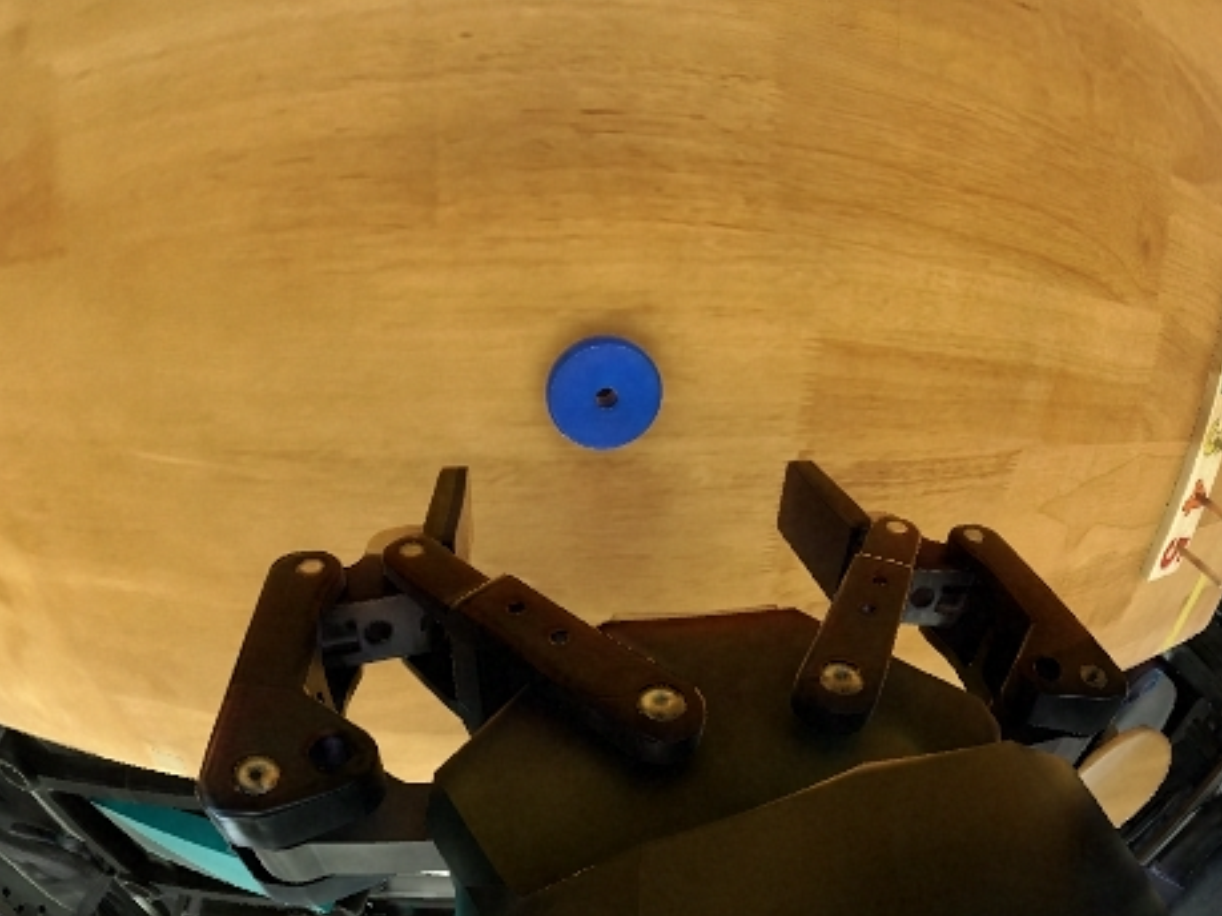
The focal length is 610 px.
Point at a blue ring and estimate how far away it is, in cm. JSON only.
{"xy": [637, 382], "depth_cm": 19.3}
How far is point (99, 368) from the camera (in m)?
0.19
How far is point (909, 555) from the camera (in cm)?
10.4
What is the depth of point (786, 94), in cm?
16.9
